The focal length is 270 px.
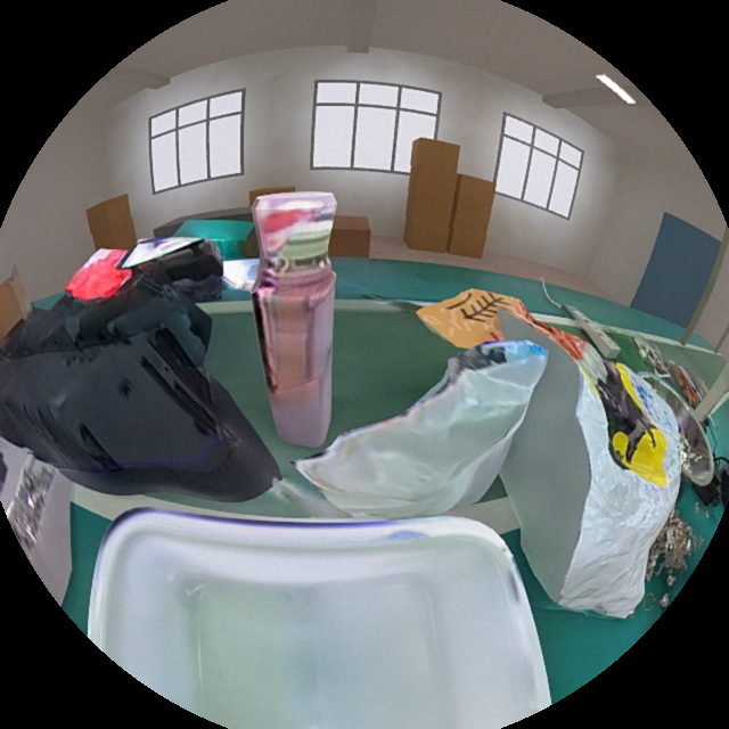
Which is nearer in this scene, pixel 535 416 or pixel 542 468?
pixel 542 468

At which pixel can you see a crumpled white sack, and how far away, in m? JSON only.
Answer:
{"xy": [608, 498], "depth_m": 0.132}

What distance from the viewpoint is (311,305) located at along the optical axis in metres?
0.17

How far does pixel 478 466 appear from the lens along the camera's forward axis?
0.20 meters

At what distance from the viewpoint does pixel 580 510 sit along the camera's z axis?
5.13 inches

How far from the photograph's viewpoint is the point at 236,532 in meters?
0.13

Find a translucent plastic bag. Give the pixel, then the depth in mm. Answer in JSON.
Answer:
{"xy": [467, 452], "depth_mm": 167}

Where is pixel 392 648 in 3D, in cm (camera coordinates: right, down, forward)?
(2.3, 23.6, 13.1)

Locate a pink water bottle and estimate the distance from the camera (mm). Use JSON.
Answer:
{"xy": [288, 368], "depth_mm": 212}

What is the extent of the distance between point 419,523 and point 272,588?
0.15m

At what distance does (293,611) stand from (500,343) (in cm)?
27.3

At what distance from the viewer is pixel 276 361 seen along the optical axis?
0.21 m

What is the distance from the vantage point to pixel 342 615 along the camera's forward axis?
155mm

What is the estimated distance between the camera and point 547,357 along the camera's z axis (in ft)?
0.61

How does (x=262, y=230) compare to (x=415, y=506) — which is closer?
(x=262, y=230)

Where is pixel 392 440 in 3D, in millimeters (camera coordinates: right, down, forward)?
(18, 49, 166)

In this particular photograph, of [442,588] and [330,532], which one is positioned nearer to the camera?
[330,532]

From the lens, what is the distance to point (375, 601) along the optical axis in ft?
0.55

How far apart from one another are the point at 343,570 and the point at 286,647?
0.328 feet

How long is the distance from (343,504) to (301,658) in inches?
6.05
